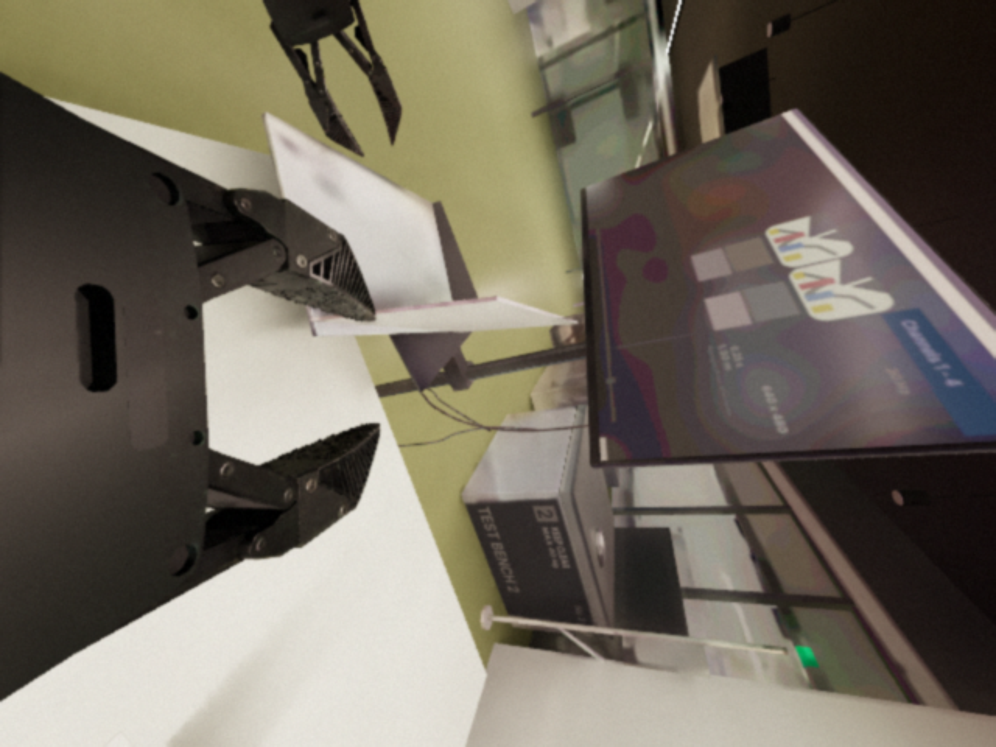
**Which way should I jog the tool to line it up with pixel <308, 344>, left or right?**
From what I can see, left.

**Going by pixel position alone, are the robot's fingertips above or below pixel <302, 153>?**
The robot's fingertips appear below pixel <302, 153> in the photo.

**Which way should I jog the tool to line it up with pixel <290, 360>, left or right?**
From what I can see, left.

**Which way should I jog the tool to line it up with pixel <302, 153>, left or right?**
From what I can see, left.

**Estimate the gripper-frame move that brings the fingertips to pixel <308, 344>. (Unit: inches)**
Using the gripper's own axes, the move from the fingertips to pixel <308, 344> is 10.5 in left, 1.6 in up and 12.8 in forward.

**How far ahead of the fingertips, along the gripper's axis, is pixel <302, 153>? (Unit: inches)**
Pixel <302, 153> is 9.2 in ahead.

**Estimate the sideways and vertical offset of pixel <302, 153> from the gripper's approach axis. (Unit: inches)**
Move the gripper 8.3 in left and 11.2 in up.

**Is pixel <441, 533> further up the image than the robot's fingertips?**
No.

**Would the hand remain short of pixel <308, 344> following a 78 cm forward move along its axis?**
no

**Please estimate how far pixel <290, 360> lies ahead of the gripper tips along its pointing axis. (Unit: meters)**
Roughly 0.290 m ahead of the tips.

